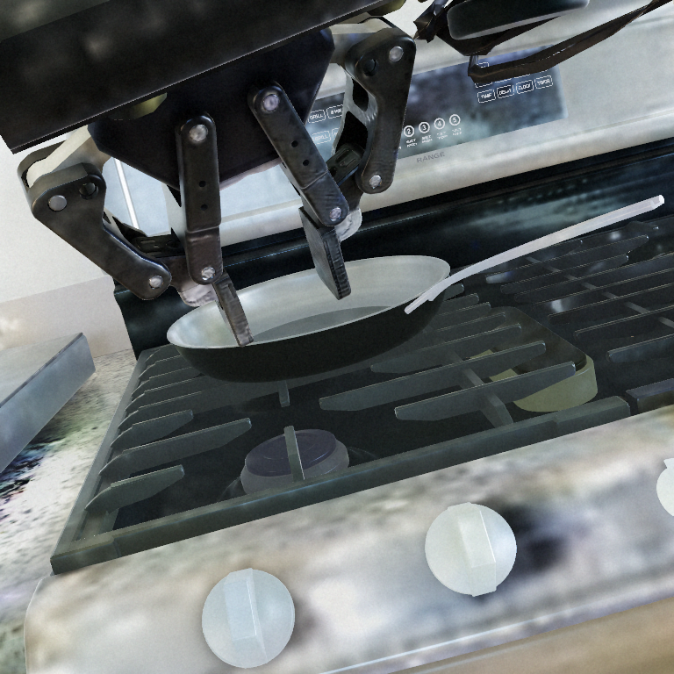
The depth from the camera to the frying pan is 64.7 cm.
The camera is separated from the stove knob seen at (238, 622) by 41.8 cm.
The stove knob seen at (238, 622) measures 4.9 cm across.
